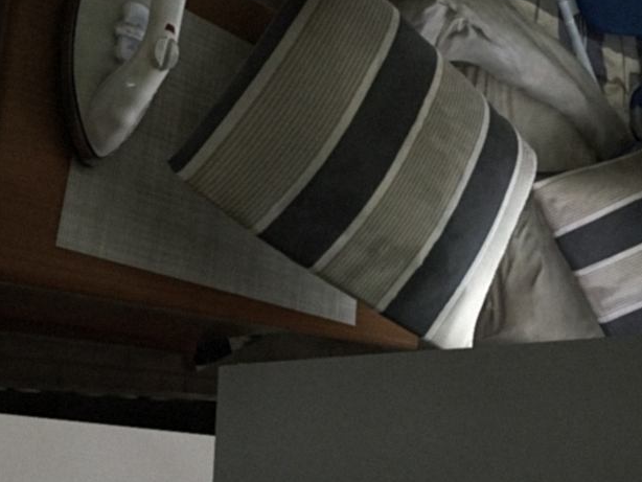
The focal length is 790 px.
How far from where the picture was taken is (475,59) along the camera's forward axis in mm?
1448

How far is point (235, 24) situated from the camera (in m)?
1.00

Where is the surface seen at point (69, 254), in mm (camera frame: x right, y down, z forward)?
(-255, 14, 793)

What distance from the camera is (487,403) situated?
1.768 feet

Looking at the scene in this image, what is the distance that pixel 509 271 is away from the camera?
4.557ft

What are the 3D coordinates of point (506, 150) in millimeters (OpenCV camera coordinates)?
(236, -116, 1006)

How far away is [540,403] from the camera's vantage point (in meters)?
0.51

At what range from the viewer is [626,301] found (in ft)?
4.24

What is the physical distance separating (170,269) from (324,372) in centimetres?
28.9

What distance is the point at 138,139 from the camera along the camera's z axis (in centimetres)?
87.1

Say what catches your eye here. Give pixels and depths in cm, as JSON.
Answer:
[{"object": "striped pillow", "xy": [372, 165], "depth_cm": 85.8}, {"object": "folded fabric", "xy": [471, 24], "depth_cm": 137.8}]

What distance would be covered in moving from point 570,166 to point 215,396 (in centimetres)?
81.5

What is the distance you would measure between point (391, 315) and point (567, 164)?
0.77 meters

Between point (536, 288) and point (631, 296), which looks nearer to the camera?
point (631, 296)

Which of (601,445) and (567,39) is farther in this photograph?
(567,39)

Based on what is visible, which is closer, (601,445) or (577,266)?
(601,445)

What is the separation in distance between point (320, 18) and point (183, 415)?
96.2 cm

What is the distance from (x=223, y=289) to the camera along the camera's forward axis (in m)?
0.92
